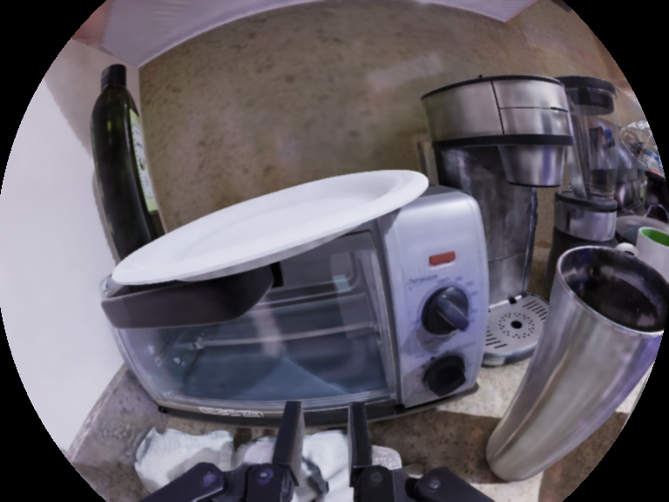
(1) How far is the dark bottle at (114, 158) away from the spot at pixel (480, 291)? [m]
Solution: 0.367 m.
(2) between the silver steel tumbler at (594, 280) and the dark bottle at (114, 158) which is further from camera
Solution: The dark bottle.
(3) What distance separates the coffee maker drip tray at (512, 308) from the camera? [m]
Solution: 0.267 m.
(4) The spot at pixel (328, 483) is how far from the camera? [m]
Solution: 0.120 m.
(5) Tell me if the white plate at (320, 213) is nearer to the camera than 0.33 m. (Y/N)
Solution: Y.
